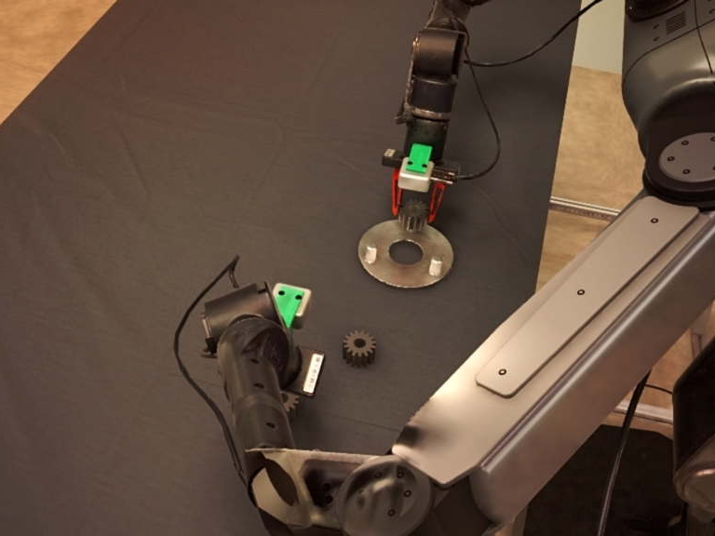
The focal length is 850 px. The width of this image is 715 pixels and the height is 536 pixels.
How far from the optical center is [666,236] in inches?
24.11

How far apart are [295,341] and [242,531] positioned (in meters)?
0.270

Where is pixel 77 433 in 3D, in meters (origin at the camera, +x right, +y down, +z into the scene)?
(-0.328, 0.194, 0.997)

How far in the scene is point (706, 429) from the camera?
1198 mm

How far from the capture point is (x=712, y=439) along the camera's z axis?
112.3 centimetres

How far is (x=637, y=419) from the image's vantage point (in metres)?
2.022

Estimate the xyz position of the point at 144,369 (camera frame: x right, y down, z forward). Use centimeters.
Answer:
(-26.6, 12.8, 106.6)

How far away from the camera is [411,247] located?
1244 millimetres

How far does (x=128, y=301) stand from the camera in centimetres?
114.3

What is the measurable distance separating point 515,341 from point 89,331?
2.262 feet

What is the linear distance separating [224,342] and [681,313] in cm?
36.2

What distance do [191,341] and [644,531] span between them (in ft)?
3.267

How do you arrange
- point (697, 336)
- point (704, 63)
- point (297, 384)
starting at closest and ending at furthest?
point (704, 63) → point (297, 384) → point (697, 336)

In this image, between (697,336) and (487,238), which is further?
(697,336)

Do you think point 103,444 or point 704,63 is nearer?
point 704,63

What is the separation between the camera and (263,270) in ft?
3.925

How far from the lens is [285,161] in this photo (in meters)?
1.365

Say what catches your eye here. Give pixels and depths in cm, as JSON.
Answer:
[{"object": "silver carrier plate", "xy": [436, 267], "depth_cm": 118.6}, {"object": "gear", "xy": [362, 353], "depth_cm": 107.4}]
